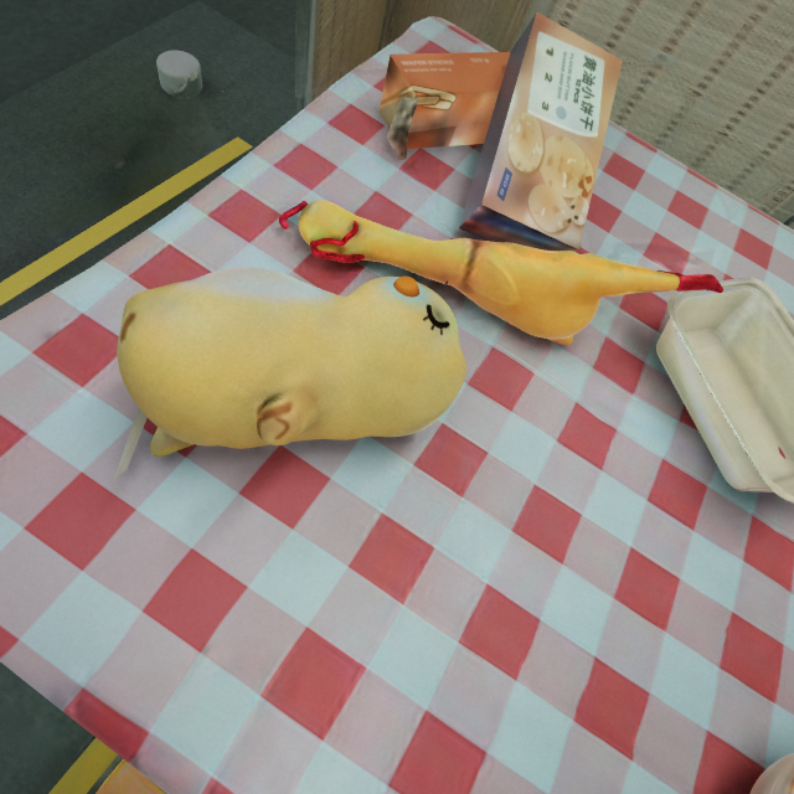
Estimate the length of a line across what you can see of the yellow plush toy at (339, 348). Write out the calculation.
Actual size: about 18.0 cm
Endpoints: (122, 380), (457, 331)
Apparent size = sqrt((457 - 122)^2 + (380 - 331)^2) = 339 px
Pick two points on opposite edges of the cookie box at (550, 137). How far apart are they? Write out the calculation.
Actual size: about 9.9 cm
Endpoints: (490, 120), (601, 152)
Apparent size = sqrt((601 - 490)^2 + (152 - 120)^2) = 116 px
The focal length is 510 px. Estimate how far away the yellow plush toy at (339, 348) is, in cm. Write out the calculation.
Depth = focal length * actual size / apparent size = 510 * 18.0 / 339 = 27.1 cm
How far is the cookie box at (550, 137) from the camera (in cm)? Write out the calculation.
Depth = focal length * actual size / apparent size = 510 * 9.9 / 116 = 43.5 cm
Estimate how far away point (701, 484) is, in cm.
39.6
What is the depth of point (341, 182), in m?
0.450
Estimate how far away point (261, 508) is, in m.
0.317
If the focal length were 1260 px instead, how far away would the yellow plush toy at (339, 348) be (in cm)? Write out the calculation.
Depth = focal length * actual size / apparent size = 1260 * 18.0 / 339 = 66.9 cm
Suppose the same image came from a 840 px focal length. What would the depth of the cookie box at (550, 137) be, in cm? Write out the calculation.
Depth = focal length * actual size / apparent size = 840 * 9.9 / 116 = 71.7 cm
